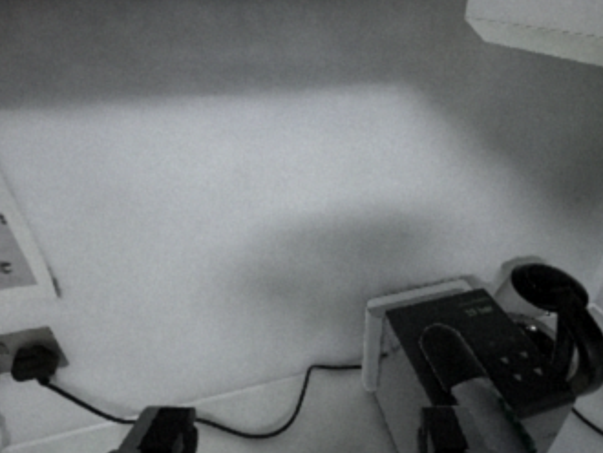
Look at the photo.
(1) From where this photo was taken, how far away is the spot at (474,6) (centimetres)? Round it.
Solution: ~16 cm
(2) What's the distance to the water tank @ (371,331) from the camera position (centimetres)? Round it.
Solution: ~60 cm
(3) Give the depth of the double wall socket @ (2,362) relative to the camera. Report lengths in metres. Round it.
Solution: ~0.58 m
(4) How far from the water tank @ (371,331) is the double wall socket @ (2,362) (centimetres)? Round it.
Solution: ~53 cm
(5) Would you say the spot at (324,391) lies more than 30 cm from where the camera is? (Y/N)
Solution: Y
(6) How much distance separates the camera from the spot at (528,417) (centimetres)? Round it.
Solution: ~43 cm
